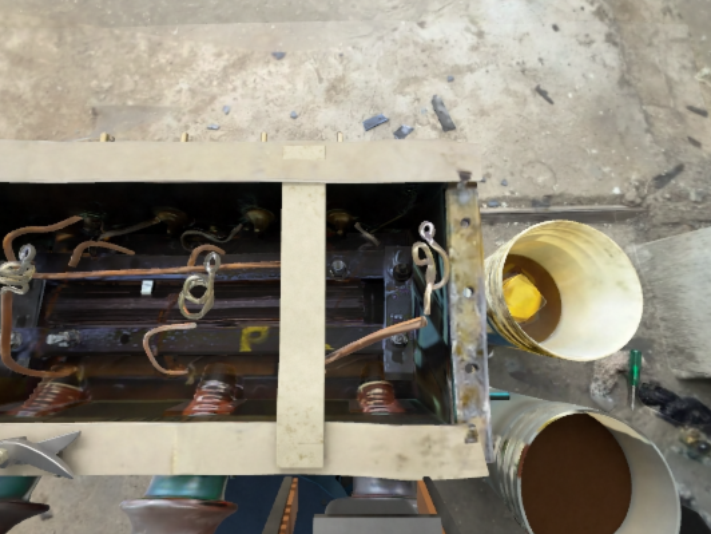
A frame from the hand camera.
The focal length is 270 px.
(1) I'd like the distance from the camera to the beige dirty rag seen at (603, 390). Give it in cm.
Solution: roughly 88.6 centimeters
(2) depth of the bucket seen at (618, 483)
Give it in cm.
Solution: roughly 57.1 centimeters
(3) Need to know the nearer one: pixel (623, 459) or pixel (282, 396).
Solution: pixel (282, 396)
